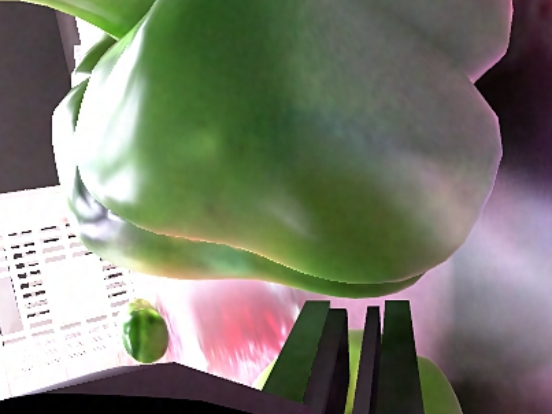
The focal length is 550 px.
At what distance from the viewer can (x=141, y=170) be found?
78mm

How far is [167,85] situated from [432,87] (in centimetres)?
3.4

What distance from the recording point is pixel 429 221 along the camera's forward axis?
78 millimetres

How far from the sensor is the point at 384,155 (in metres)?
0.071

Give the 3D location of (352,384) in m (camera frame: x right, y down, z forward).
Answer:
(0.021, 0.046, 0.142)

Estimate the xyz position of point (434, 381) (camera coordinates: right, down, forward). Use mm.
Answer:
(46, 51, 154)

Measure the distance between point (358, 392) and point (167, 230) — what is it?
0.036 meters

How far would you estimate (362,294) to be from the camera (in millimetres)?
105

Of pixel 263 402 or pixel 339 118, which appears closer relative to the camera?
pixel 263 402

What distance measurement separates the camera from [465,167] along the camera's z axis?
7.7 cm

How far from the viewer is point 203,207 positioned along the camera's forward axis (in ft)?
0.255

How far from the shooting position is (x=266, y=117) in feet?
0.224

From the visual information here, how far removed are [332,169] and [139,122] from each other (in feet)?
0.082

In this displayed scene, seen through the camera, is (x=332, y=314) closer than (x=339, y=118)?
No

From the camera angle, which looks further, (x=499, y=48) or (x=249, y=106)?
(x=499, y=48)

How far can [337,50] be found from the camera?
6.8 centimetres

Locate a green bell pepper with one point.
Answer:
(243, 113)

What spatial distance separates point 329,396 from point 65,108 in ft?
0.269
